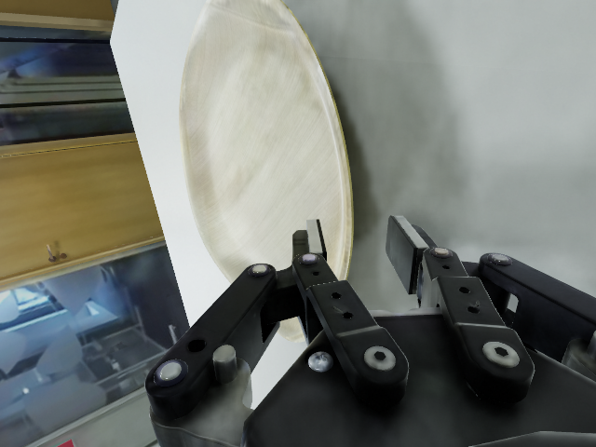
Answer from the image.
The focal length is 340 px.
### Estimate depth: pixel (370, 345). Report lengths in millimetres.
About 74 millimetres.

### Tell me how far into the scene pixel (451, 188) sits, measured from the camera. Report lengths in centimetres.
About 15.8 centimetres.

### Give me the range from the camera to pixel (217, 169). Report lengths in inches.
About 13.6 inches.

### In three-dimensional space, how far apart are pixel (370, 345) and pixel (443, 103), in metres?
About 0.120 metres.

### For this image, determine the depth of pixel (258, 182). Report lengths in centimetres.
About 29.2 centimetres.

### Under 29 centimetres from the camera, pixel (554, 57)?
Yes.

